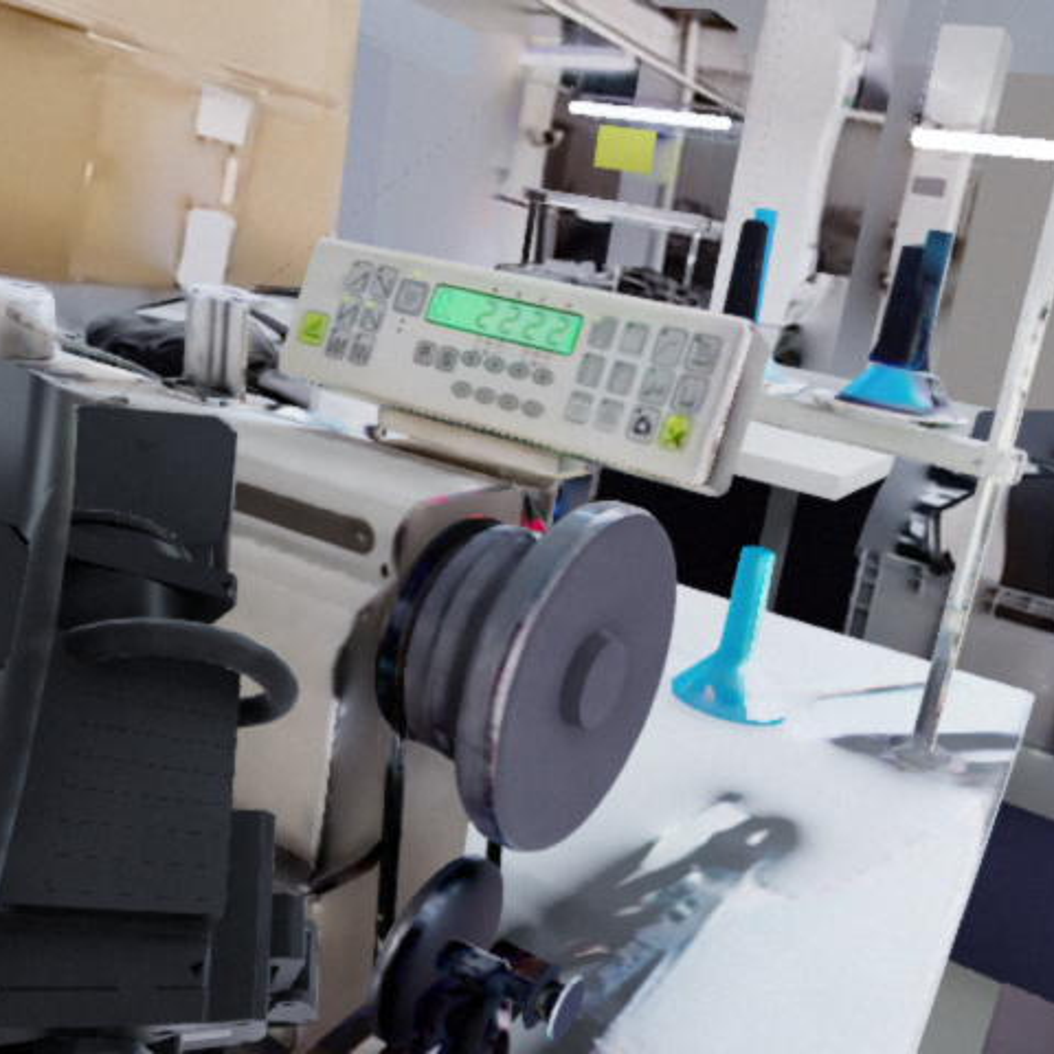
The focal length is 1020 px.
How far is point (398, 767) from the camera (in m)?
0.410
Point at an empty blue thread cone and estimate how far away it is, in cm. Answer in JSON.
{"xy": [738, 694], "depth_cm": 81.4}
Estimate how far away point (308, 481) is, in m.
0.409
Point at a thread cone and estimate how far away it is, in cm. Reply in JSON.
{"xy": [907, 304], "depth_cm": 77.0}
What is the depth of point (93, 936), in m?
0.161
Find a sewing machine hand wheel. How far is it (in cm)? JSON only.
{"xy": [523, 613], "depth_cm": 34.3}
